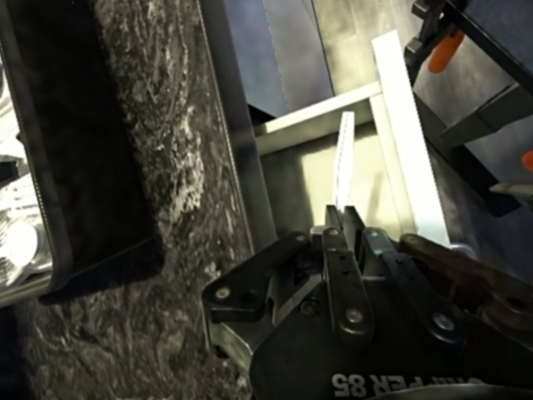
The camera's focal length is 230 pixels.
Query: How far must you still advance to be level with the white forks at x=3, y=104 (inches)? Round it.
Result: 3 inches along the approach axis.
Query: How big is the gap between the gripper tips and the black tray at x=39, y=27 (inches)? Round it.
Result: That's about 11 inches.
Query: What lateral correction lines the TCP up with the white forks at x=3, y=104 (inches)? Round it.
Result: 12 inches left, more or less.
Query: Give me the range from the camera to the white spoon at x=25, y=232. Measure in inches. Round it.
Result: The depth is 7 inches.
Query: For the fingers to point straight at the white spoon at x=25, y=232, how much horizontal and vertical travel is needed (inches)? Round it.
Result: The move is 10 inches left and 1 inch down.
